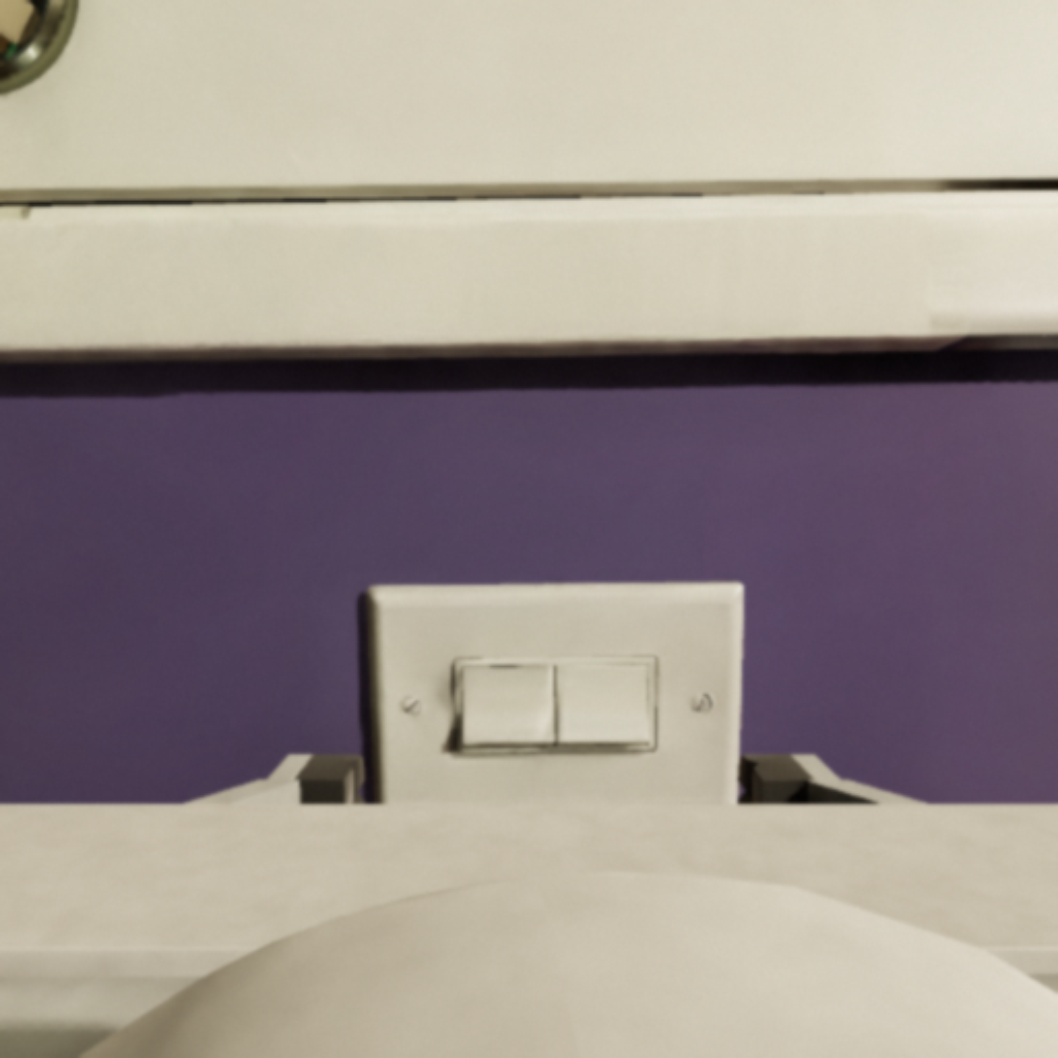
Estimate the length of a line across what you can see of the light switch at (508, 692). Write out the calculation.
Actual span ~ 12.4 cm
Opposite edges: (370, 692), (741, 692)
Span in pixels = 741 - 370 = 371 px
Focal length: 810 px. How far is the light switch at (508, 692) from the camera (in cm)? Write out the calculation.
Distance = focal length * actual span / span in pixels = 810 * 12.4 / 371 = 27.1 cm
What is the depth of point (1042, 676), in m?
0.274
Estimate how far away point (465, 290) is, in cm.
23.9
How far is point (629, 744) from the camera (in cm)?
27.0
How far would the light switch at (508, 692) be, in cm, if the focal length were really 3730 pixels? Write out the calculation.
Distance = focal length * actual span / span in pixels = 3730 * 12.4 / 371 = 124.7 cm
